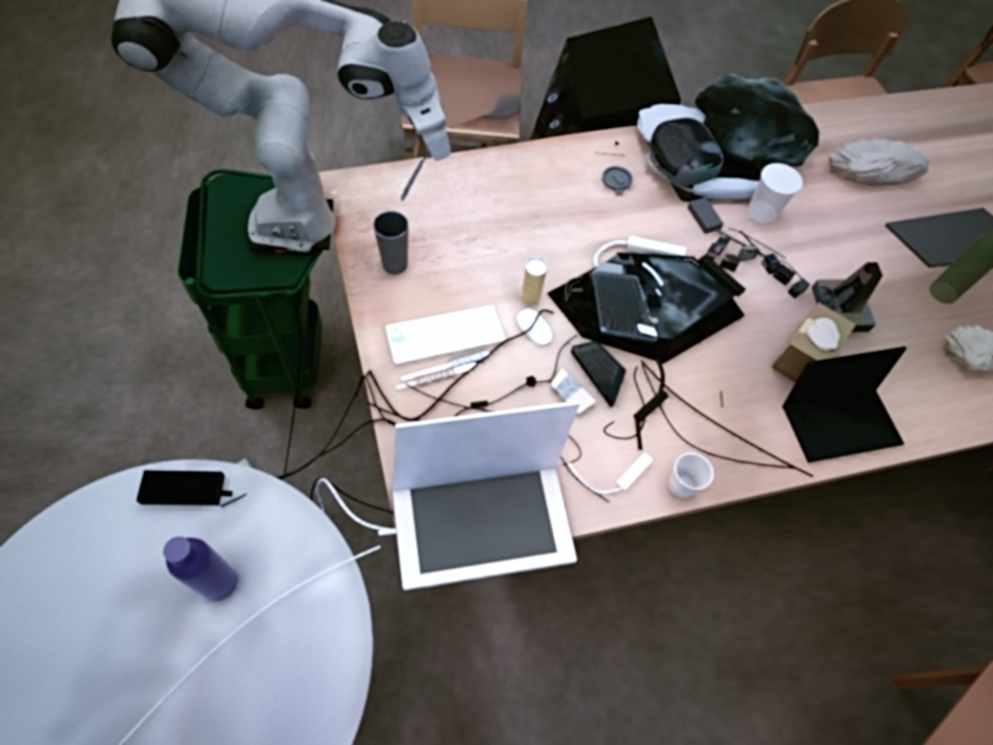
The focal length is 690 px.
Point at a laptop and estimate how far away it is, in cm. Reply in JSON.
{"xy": [443, 492], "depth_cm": 149.0}
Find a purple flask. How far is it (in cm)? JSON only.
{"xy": [178, 552], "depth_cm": 116.0}
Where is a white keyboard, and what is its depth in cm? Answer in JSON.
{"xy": [423, 339], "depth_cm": 168.7}
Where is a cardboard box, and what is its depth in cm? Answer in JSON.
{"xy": [806, 348], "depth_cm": 162.1}
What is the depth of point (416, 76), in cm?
131.9
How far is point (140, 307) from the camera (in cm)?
255.3
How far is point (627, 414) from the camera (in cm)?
163.2
